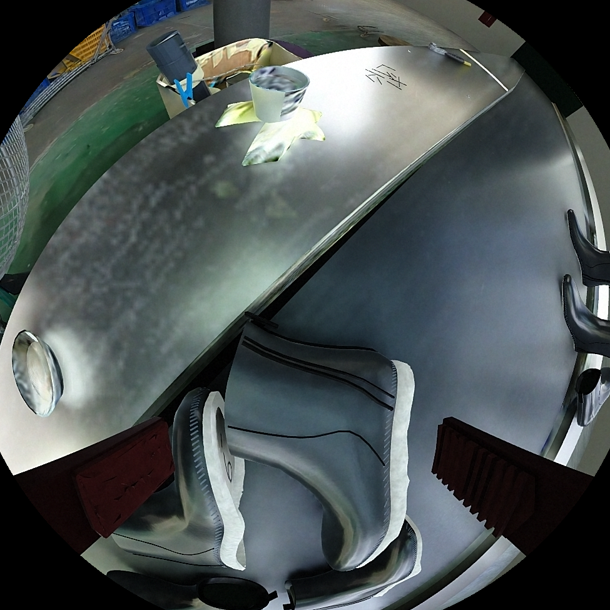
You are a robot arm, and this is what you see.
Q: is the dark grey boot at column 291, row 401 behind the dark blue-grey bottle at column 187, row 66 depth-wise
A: no
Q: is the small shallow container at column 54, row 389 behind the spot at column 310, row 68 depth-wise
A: no
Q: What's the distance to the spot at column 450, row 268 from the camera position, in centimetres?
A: approx. 24.0cm
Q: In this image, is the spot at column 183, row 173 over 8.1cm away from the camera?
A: yes
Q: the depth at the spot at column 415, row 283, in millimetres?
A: approx. 230mm
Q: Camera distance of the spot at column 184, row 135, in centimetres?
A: approx. 16.9cm
